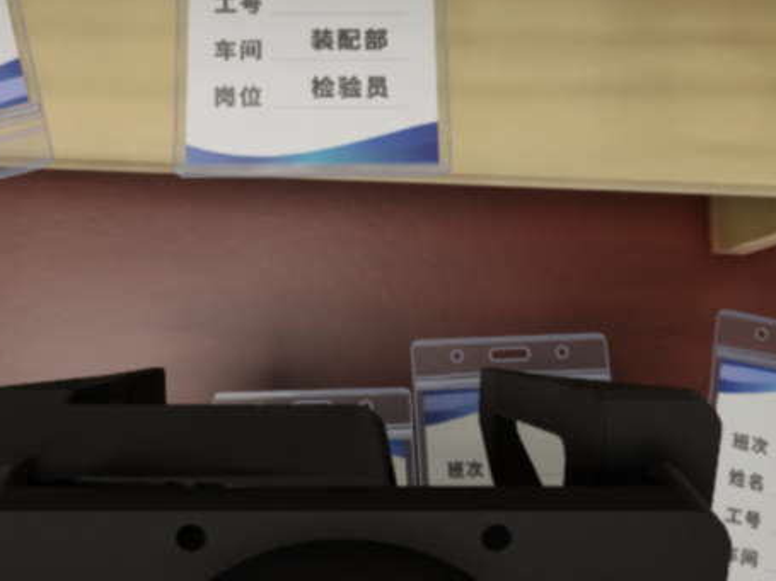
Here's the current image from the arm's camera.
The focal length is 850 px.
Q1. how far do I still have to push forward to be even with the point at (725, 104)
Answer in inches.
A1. Around 0.8 inches.

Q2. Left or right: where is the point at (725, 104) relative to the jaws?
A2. Right.

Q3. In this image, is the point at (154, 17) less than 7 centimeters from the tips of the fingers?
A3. No.

